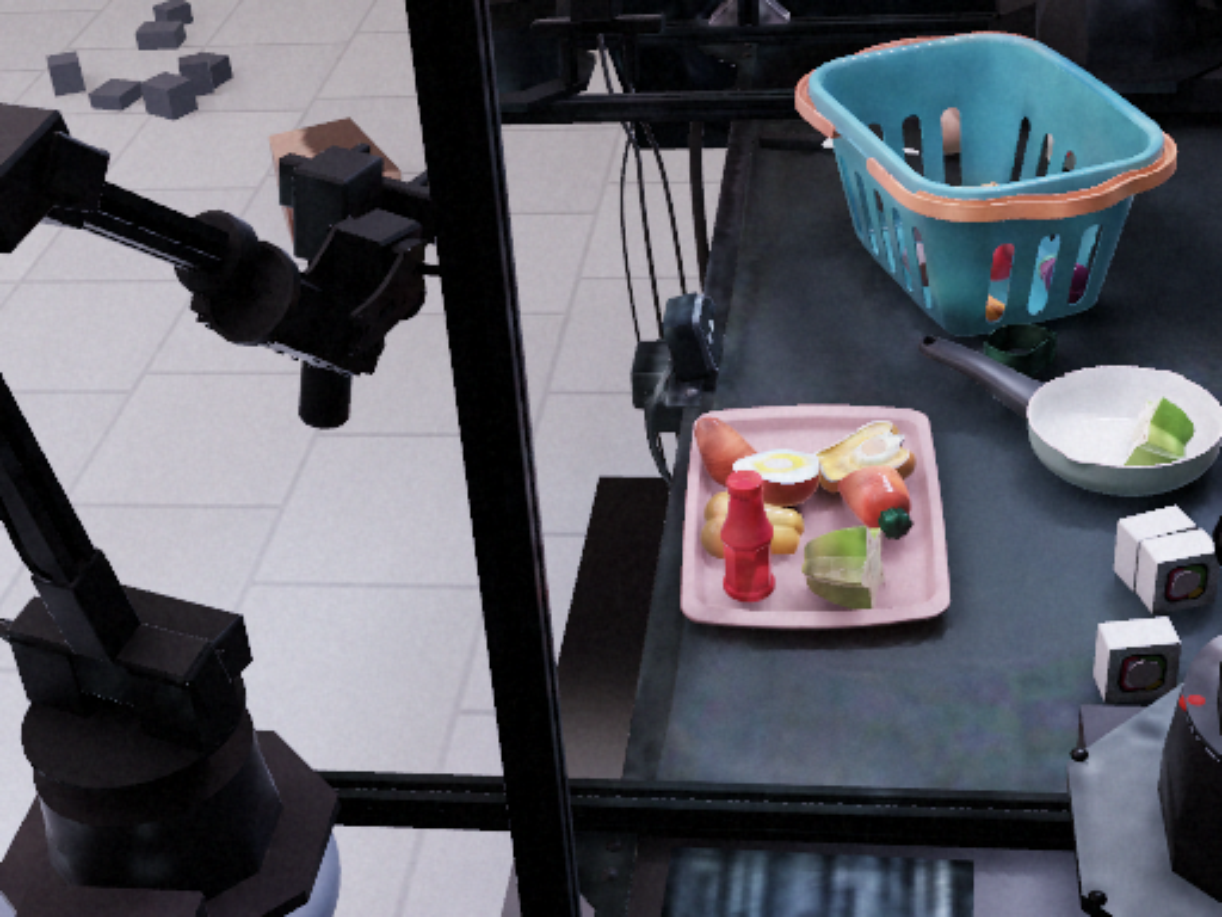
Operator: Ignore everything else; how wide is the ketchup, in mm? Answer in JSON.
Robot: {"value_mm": 29}
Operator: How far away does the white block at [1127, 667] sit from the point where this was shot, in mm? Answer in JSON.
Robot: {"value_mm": 972}
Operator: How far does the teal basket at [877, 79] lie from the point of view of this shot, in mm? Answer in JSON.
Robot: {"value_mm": 1405}
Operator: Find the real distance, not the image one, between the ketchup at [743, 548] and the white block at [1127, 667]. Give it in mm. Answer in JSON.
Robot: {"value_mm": 214}
